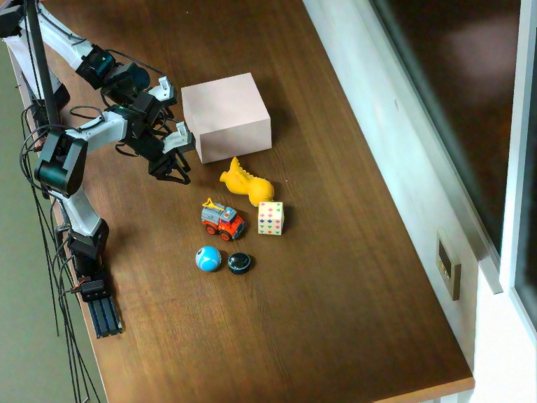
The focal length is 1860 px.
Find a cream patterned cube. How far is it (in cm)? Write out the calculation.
Position in the image: (268, 210)
Endpoints: (270, 202), (270, 234)
Apparent span = 234 − 202 = 32 px
Real span ≈ 7.8 cm
Distance = focal length × real span ÷ apparent span = 1860 × 7.8 ÷ 32 = 453.4 cm
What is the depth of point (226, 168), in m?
4.698
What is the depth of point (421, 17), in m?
4.119
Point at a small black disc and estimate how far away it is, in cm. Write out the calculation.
Position in the image: (237, 262)
Endpoints: (227, 263), (249, 263)
Apparent span = 249 − 227 = 22 px
Real span ≈ 5.2 cm
Distance = focal length × real span ÷ apparent span = 1860 × 5.2 ÷ 22 = 439.6 cm
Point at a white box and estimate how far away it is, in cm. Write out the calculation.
Position in the image: (233, 117)
Endpoints: (188, 126), (266, 109)
Apparent span = √((266 − 188)² + (126 − 109)²) = 80 px
Real span ≈ 21.3 cm
Distance = focal length × real span ÷ apparent span = 1860 × 21.3 ÷ 80 = 495.2 cm
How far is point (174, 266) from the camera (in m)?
4.470
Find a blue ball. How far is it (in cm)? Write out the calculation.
Position in the image: (213, 257)
Endpoints: (195, 258), (220, 258)
Apparent span = 220 − 195 = 25 px
Real span ≈ 5.9 cm
Distance = focal length × real span ÷ apparent span = 1860 × 5.9 ÷ 25 = 439.0 cm
